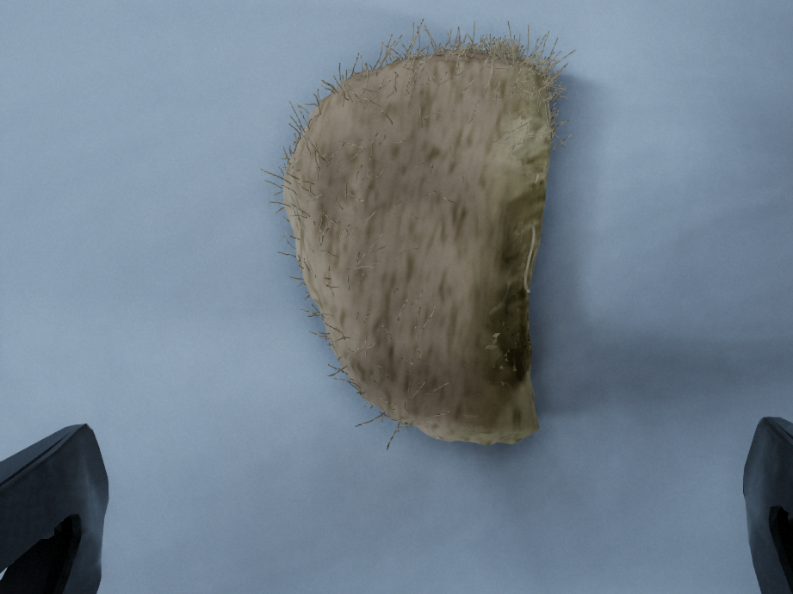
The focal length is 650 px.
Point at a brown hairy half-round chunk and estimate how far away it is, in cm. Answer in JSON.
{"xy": [447, 225], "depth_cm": 13.6}
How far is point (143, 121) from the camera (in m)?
0.17
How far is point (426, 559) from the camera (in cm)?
15.5
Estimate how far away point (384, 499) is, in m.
0.16
